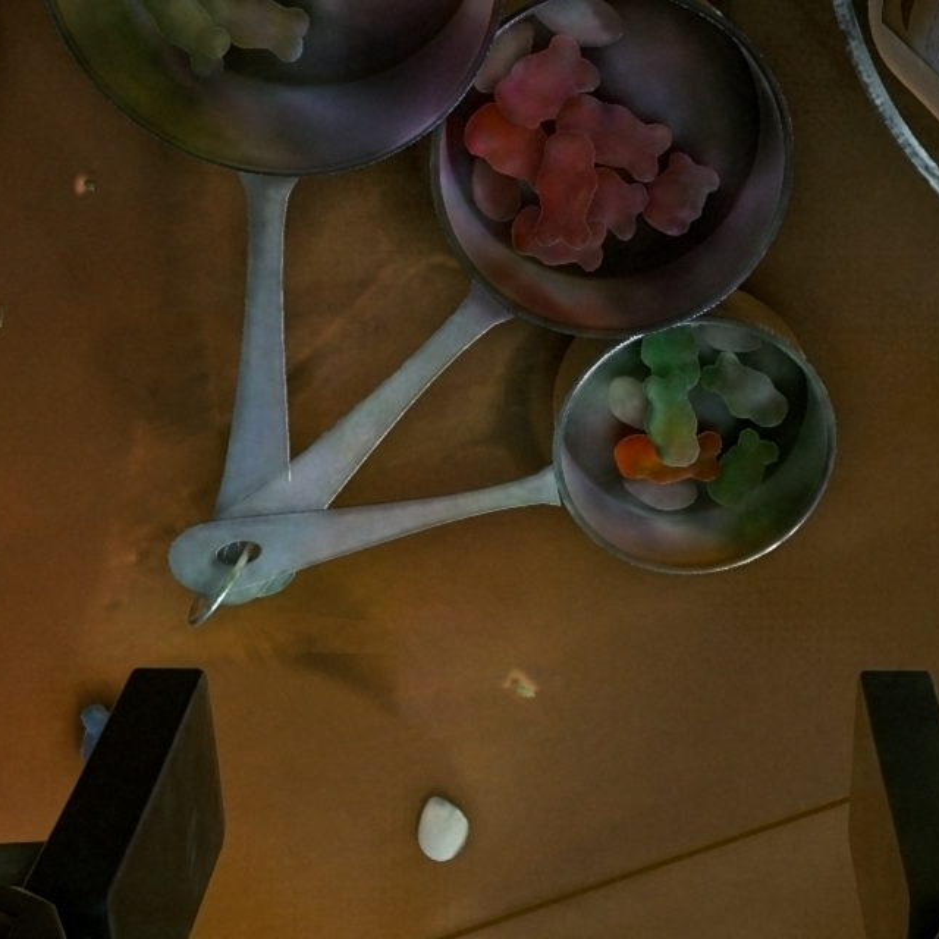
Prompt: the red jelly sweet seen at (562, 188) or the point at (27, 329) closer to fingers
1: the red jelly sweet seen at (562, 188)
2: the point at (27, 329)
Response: 1

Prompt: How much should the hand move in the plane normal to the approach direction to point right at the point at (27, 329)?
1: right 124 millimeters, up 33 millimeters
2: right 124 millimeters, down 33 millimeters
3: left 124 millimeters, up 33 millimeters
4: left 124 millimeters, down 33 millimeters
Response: 4

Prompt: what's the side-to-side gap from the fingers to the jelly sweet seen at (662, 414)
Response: Right 18 millimeters.

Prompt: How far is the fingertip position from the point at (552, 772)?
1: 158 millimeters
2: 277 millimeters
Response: 2

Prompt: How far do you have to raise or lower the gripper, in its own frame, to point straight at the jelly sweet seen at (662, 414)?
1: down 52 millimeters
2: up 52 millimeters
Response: 1

